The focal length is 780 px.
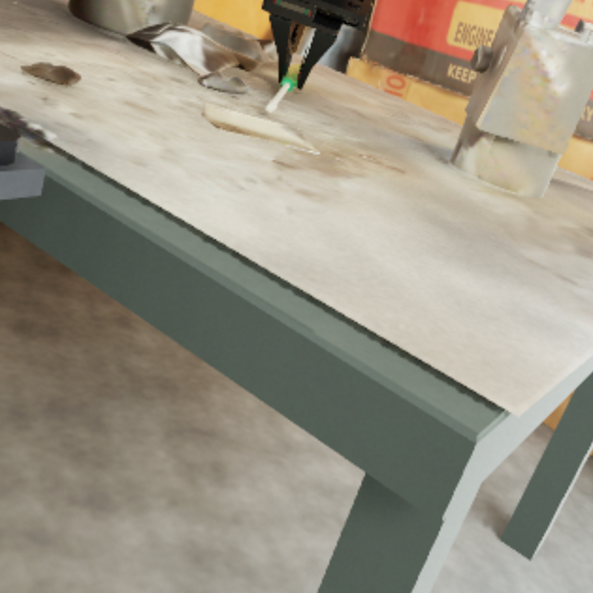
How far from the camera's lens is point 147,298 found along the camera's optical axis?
1.189 ft

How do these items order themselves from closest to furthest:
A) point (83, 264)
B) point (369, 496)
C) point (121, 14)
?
point (369, 496) → point (83, 264) → point (121, 14)

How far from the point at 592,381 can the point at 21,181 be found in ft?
2.176

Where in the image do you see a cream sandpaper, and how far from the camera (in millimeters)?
(270, 132), 566 millimeters

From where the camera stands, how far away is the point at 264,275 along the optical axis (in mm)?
352

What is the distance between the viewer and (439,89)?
51.70 inches

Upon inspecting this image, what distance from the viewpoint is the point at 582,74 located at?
1.969 ft

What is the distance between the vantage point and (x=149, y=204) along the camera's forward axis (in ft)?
1.275

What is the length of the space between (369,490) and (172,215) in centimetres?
15.9

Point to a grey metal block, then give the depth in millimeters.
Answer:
[524, 134], 621 millimeters

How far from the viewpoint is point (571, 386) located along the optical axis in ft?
1.381

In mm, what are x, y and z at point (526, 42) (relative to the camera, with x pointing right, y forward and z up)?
(177, 588, 196)

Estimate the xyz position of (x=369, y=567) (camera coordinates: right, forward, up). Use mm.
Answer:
(33, 354, -121)

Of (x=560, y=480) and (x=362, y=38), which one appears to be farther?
(x=362, y=38)

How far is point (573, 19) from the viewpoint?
113.1 centimetres

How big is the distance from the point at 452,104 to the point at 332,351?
107.3 cm

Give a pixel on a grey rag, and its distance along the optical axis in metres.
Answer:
[198,51], 0.700 metres

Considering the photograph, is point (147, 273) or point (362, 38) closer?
point (147, 273)

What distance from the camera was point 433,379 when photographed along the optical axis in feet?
1.017

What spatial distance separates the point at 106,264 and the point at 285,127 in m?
0.263
